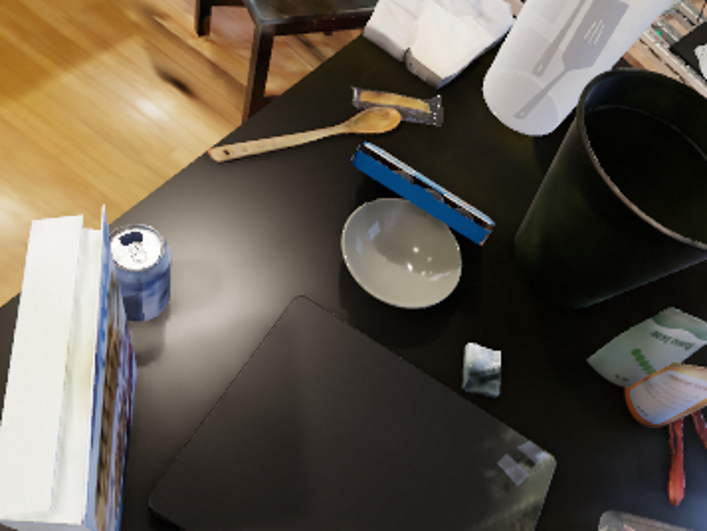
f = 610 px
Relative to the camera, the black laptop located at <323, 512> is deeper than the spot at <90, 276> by 21.8 cm.
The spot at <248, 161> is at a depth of 86.6 cm.
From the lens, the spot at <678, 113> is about 79.1 cm away.
